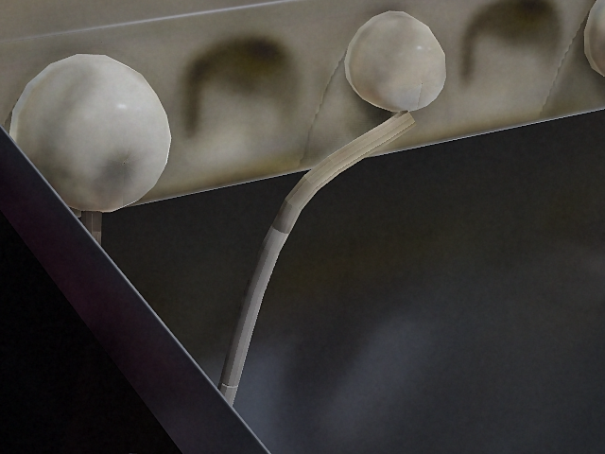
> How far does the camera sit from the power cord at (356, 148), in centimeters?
41.0
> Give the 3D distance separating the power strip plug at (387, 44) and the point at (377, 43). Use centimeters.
0.3
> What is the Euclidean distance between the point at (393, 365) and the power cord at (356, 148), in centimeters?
17.7
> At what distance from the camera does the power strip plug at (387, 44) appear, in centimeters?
40.4
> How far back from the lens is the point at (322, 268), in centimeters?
52.8
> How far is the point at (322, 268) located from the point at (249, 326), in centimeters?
10.6
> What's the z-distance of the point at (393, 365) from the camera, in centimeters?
57.0
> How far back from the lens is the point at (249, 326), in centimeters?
42.5
